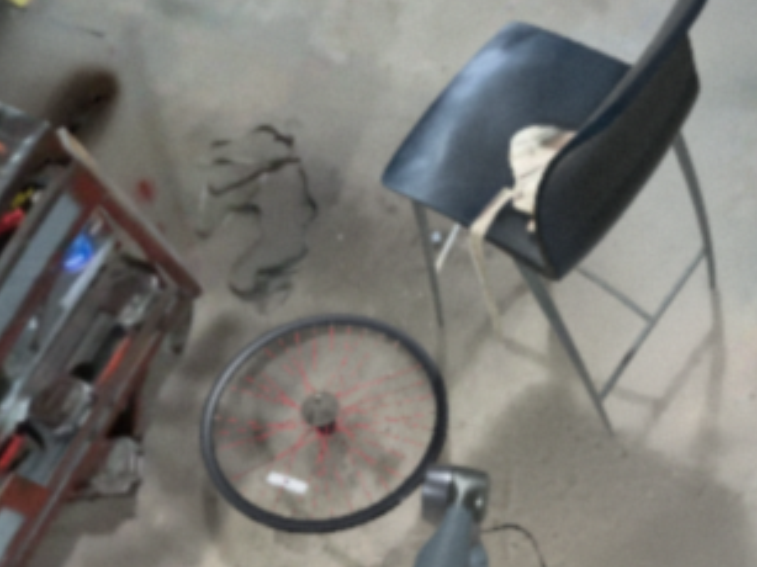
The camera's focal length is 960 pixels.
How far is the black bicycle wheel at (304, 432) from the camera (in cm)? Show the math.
Actual size ≈ 59.5 cm
Endpoints: (212, 479), (437, 367)
Apparent size = √((437 − 212)² + (479 − 367)²) = 251 px
Depth = focal length × actual size / apparent size = 960 × 59.5 / 251 = 227.6 cm
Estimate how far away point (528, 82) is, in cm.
180.1
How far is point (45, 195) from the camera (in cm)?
186.8
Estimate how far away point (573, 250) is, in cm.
157.1
